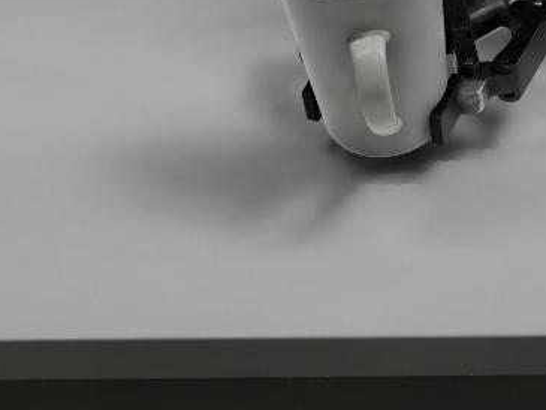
Q1. how far away is the white mug located at <376, 89> from the point at <419, 202>
Use a full sentence.
A1. distance from the point at <419, 202> to the white mug located at <376, 89> is roughly 9.8 centimetres

Q2. Measure how far the point at <222, 168> and the point at <270, 256> are from each other. Use a full sentence.
A2. The point at <222, 168> and the point at <270, 256> sit about 9.6 centimetres from each other.

Q3. Please report the distance between the lens and the point at <222, 168>. Use a full sentence.
A3. The z-distance from the camera to the point at <222, 168> is 87.0 centimetres.

Q4. How far back from the lens is the white mug located at <376, 89>? Use a full sentence.
A4. The scene depth at the white mug located at <376, 89> is 75.8 centimetres.

Q5. What's the camera's distance to the point at <419, 202>? Use a full sentence.
A5. The picture puts the point at <419, 202> at a depth of 83.4 centimetres.

